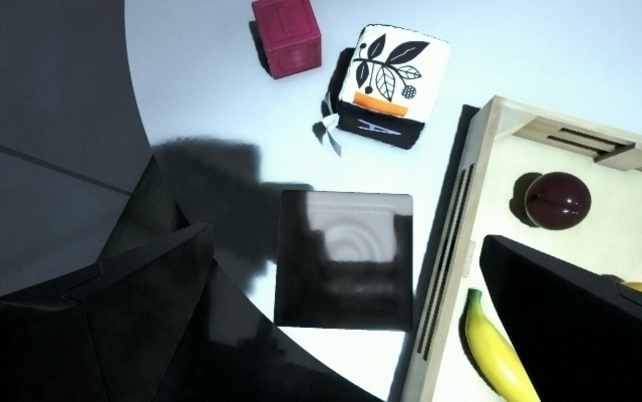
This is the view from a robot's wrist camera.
In image space, the end effector points at the grey block after moving down.
Aligning the TCP with the dark fruit seen at (566, 199) requires a shift to the right.
To line the gripper up with the crimson cube seen at (280, 41) in its own frame, it must move 0.06 m up.
The gripper-frame move from the fingertips to pixel (299, 298) is 0.02 m left, 0.03 m down and 0.02 m forward.
The in-plane displacement between the gripper axis and pixel (495, 60) amounts to 0.17 m right and 0.04 m up.
Only counting the approach direction, the dark fruit seen at (566, 199) is forward of the fingertip plane by 0.19 m.
